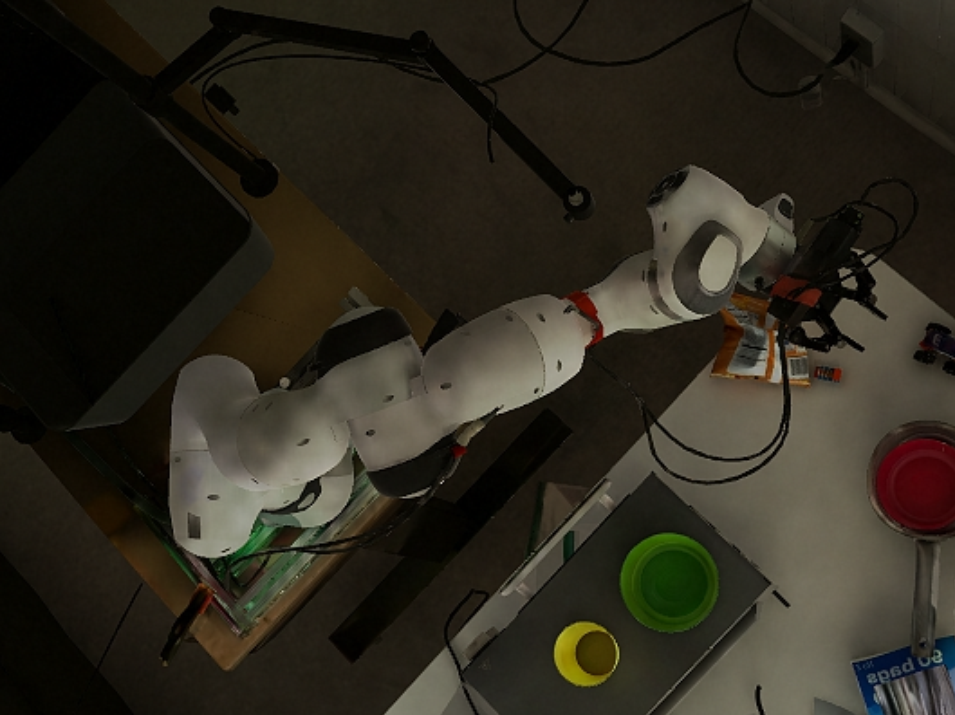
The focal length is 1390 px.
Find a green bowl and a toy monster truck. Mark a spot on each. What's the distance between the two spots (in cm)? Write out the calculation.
Green bowl: at (667, 589), depth ~ 171.9 cm
Toy monster truck: at (952, 347), depth ~ 182.2 cm
Gap across the image ~ 49.4 cm
Depth gap = 182.2 - 171.9 = 10.3 cm
Total distance = sqrt(gap across the image**2 + depth gap**2) = sqrt(49.4**2 + 10.3**2) = 50.5 cm
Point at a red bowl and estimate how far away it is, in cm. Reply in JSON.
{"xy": [912, 497], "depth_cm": 184.4}
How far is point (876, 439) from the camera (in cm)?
187.8
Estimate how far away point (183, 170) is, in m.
2.29
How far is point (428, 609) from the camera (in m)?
2.79
